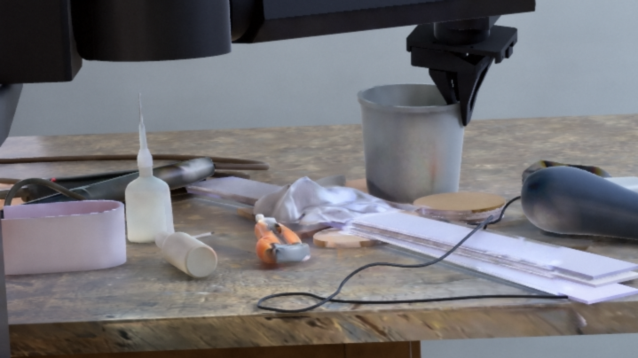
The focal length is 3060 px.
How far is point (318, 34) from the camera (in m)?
2.637
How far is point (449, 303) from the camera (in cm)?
276.7
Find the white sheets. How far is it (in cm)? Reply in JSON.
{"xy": [586, 298], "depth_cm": 275.2}
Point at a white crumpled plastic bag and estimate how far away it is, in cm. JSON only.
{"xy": [332, 192], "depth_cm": 312.0}
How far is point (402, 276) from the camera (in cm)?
287.7
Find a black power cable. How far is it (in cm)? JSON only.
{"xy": [349, 276], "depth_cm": 280.9}
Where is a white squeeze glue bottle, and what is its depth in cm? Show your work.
Position in the image: (148, 223)
Edges: (139, 93), (151, 242)
Size in pixels = √((151 - 139)² + (242 - 93)²) = 149 px
Physical size ≈ 15.0 cm
Distance = focal length · physical size / size in pixels = 3060 · 15.0 / 149 = 308.1 cm
